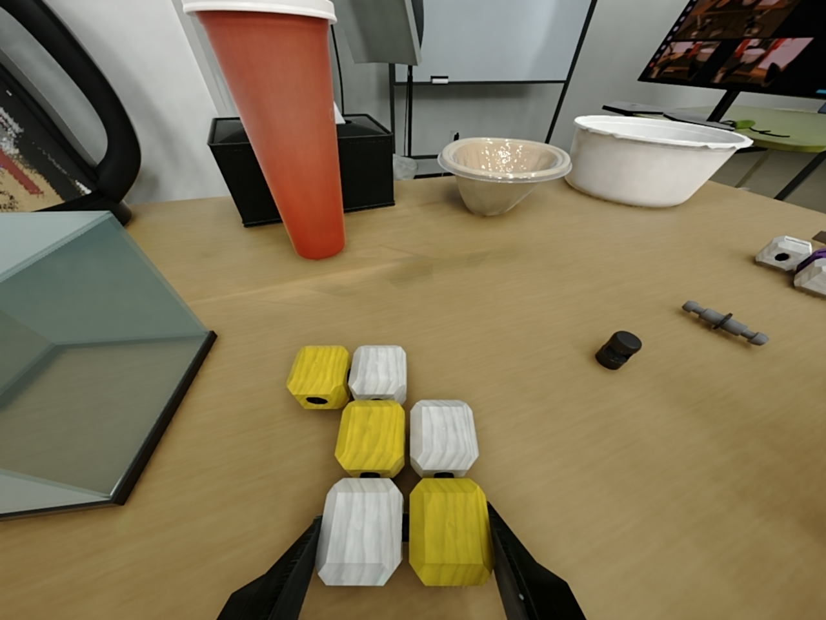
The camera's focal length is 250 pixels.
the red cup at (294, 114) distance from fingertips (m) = 0.246
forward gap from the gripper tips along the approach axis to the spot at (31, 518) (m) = 0.009
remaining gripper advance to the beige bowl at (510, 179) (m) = 0.194
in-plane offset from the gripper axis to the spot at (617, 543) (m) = 0.097 to the right, 0.026 down
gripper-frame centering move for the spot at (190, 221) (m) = 0.284 to the left, 0.180 up
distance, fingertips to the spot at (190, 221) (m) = 0.407
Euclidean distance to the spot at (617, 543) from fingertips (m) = 0.101
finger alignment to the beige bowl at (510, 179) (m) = 0.113 to the right, 0.216 up
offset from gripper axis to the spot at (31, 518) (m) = 0.171 to the left, 0.015 down
